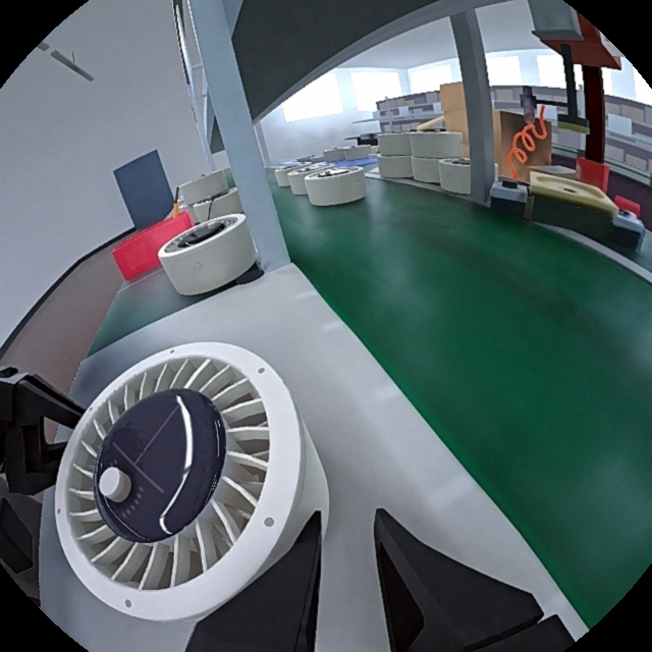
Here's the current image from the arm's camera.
Wrist camera up/down from the tool axis toward the grey upright post at pixel (239, 156): up
gripper advance to level with the grey upright post at pixel (239, 156): 19.3 cm
Tool tip up/down in camera frame to the spot at pixel (581, 269): up
